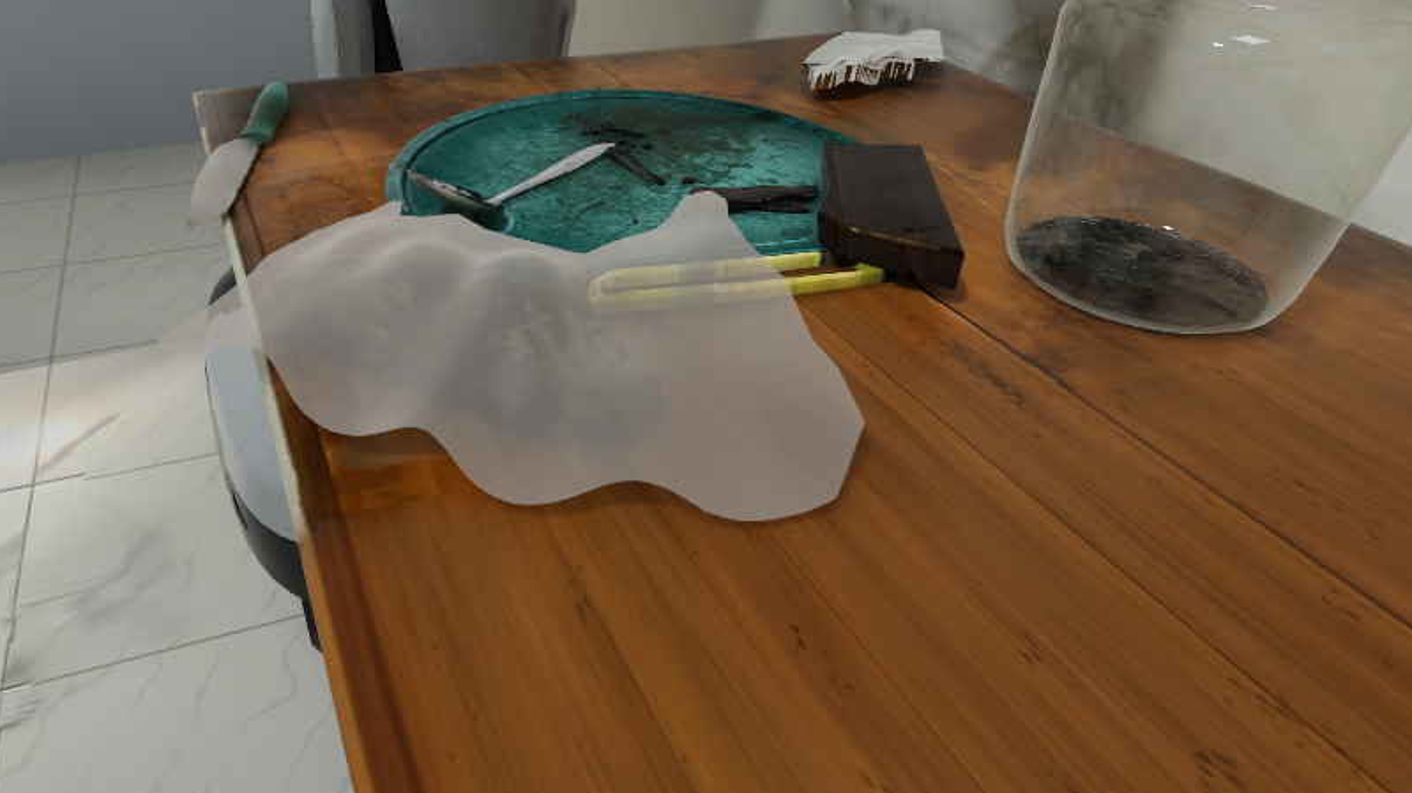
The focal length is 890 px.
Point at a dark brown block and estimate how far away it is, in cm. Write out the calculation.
Pixel: (903, 219)
Edges: (820, 209), (950, 218)
Size in the image = sqrt((950 - 820)^2 + (218 - 209)^2) = 130 px
Actual size ≈ 6.3 cm
Depth = focal length * actual size / size in the image = 890 * 6.3 / 130 = 43.1 cm
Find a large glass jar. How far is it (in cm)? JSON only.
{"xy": [1276, 101], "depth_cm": 34.0}
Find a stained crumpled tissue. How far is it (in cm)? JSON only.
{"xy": [822, 78], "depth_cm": 66.7}
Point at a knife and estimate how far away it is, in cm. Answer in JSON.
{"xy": [212, 198], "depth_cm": 50.5}
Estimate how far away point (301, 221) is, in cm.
49.0
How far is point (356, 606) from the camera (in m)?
0.276
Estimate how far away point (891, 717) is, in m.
0.248
